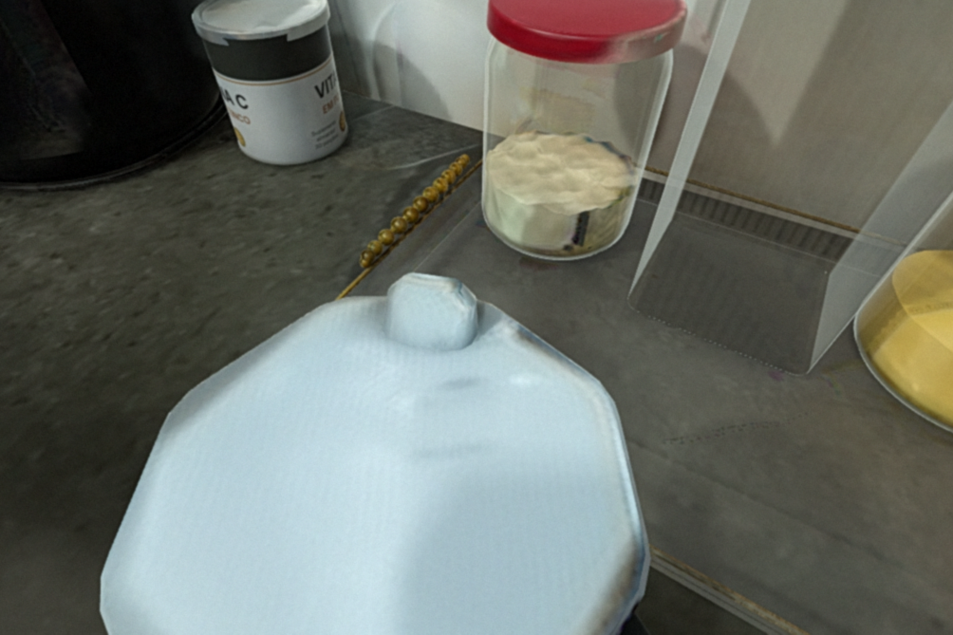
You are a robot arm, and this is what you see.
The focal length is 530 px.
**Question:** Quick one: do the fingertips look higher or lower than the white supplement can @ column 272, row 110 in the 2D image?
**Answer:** lower

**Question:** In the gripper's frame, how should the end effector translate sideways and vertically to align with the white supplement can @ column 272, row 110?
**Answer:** left: 12.7 centimetres, up: 2.9 centimetres

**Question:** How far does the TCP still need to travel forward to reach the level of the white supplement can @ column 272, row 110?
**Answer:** 34.7 centimetres

